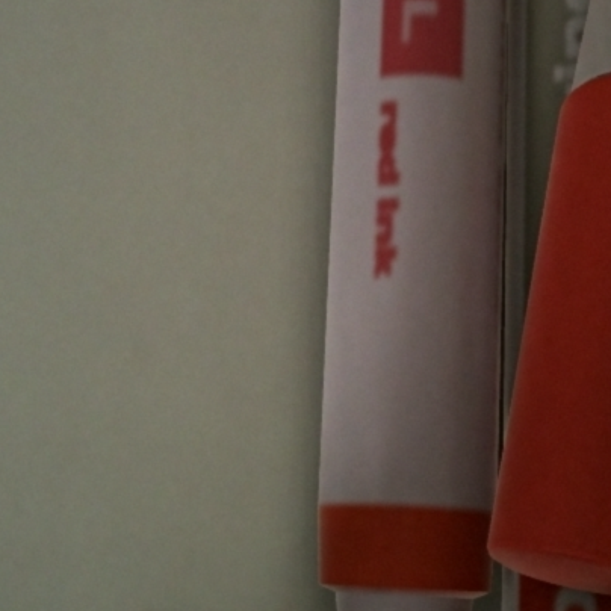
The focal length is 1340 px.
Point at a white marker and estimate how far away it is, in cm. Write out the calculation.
Location: (371, 516)
Edges: (332, 175), (503, 183)
Span in the image = sqrt((503 - 332)^2 + (183 - 175)^2) = 171 px
True span ≈ 1.5 cm
Distance = focal length * true span / span in the image = 1340 * 1.5 / 171 = 11.8 cm
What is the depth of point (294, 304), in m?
0.131
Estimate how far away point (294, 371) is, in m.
0.129
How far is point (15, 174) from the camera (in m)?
0.132
